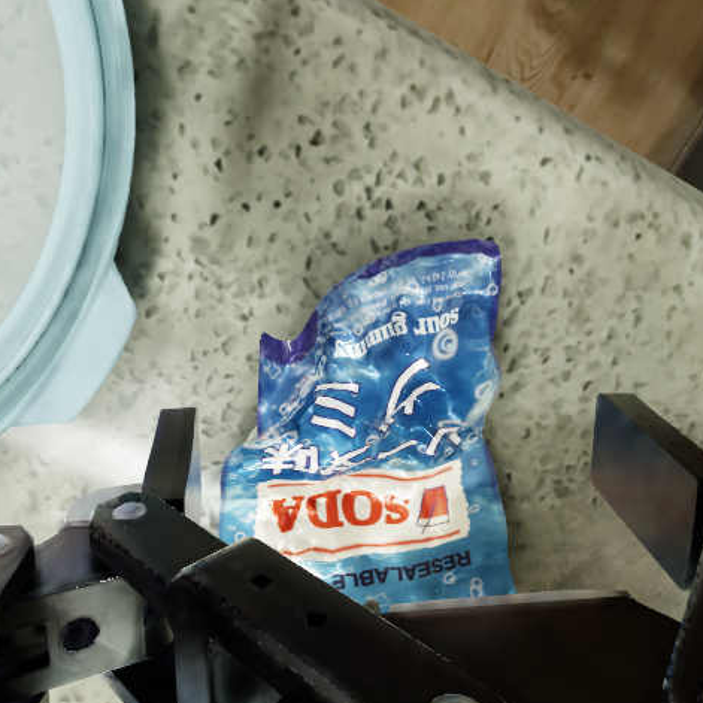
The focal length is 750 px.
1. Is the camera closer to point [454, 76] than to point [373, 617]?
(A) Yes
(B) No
(B) No
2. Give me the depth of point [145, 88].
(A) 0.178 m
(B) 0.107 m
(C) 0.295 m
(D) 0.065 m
(A) 0.178 m
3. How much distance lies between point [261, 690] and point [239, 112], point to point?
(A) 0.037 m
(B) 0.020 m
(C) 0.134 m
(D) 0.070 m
(C) 0.134 m
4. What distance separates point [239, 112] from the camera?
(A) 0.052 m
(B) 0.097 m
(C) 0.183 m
(C) 0.183 m
